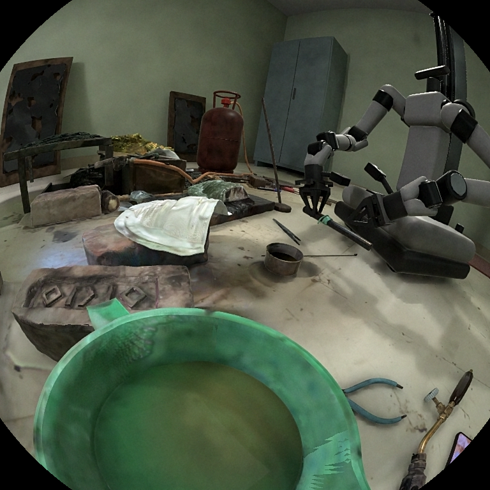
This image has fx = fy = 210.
Tell me how wide the small round pot near (x=282, y=265) is. (Unit: inches) Number only. 3.1
please estimate depth for the brick near (x=53, y=211)
(Unit: inches) Number only. 17.2
If you measured straight from the white mold shell near (x=173, y=224) to the blue handled pliers near (x=366, y=413) with a ruler, what would you get in inches? Number only. 15.2
closest to cam between the black tube near (x=368, y=246) and the blue handled pliers near (x=366, y=413)? blue handled pliers
